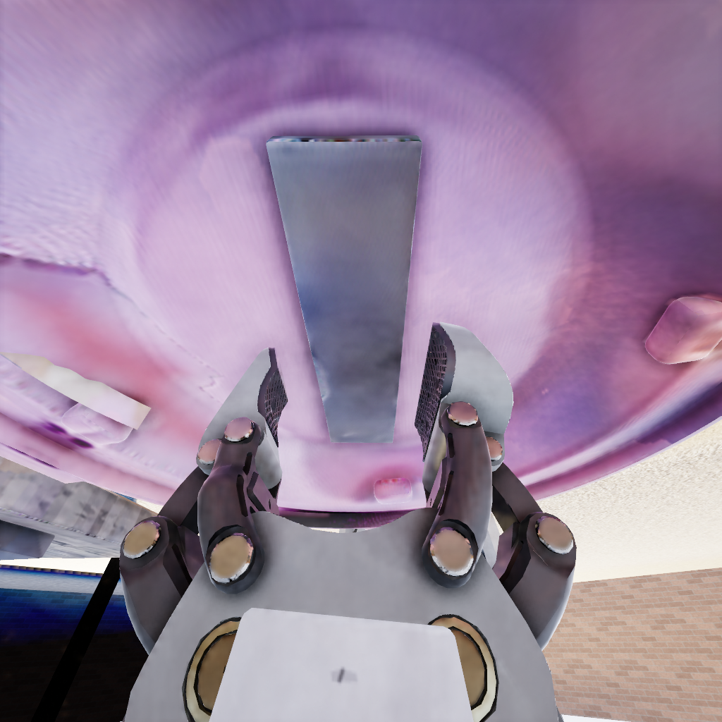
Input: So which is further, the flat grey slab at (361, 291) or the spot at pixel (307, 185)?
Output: The flat grey slab at (361, 291)
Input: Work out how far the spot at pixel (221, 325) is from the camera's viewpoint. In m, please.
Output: 0.129 m
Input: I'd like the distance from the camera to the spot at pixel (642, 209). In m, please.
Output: 0.087 m
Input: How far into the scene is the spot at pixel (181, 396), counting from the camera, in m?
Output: 0.159 m
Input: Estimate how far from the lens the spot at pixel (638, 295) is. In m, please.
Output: 0.106 m
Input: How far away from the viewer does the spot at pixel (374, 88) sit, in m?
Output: 0.074 m
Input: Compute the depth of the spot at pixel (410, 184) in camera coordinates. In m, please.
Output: 0.083 m
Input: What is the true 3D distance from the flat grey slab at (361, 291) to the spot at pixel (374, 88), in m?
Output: 0.056 m
